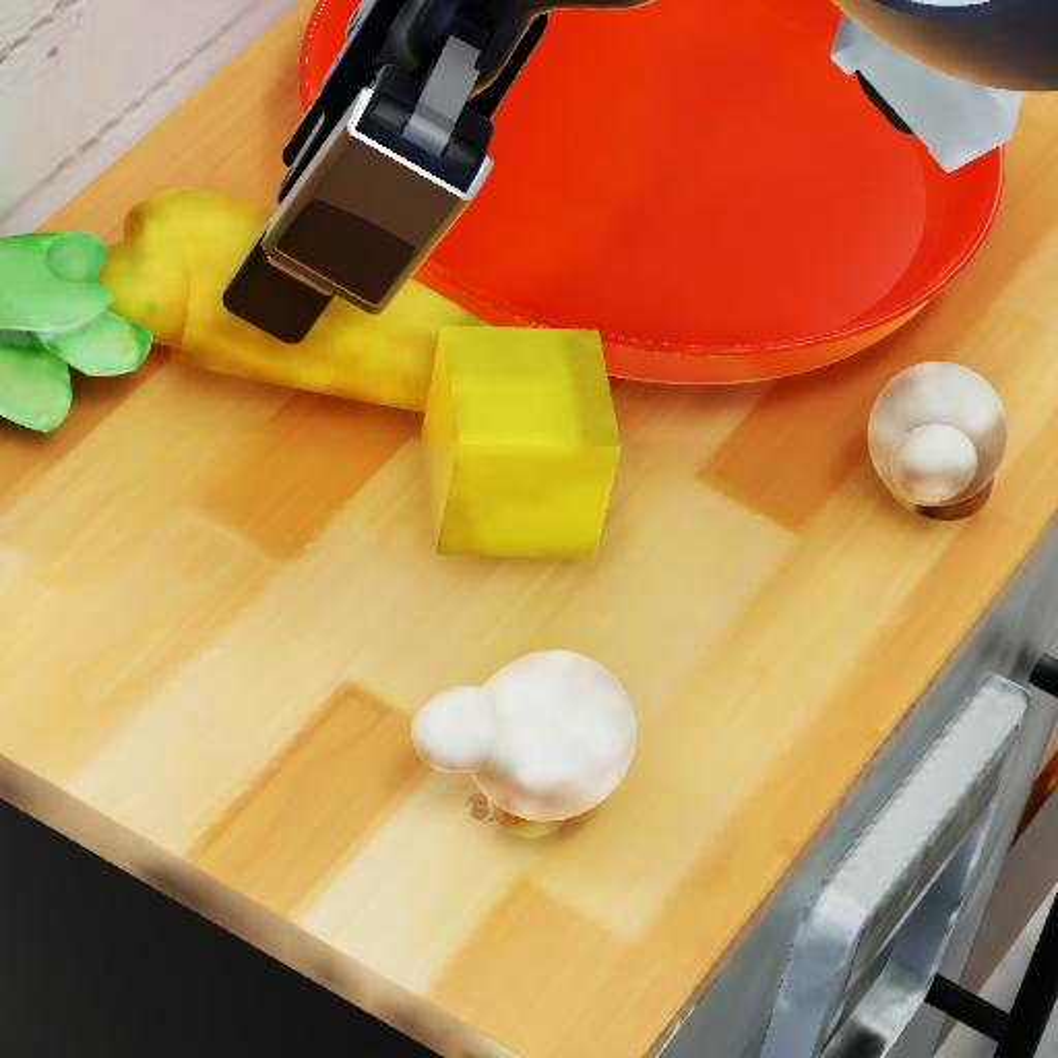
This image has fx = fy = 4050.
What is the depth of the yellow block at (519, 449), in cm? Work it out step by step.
Physical size ≈ 5.3 cm
Edges: (518, 555), (522, 328)
Size in the image = sqrt((522 - 518)^2 + (555 - 328)^2) = 227 px
Depth = focal length * physical size / size in the image = 4050 * 5.3 / 227 = 94.6 cm
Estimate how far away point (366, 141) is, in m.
0.838
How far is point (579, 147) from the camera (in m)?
1.044
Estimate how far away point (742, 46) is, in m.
1.083
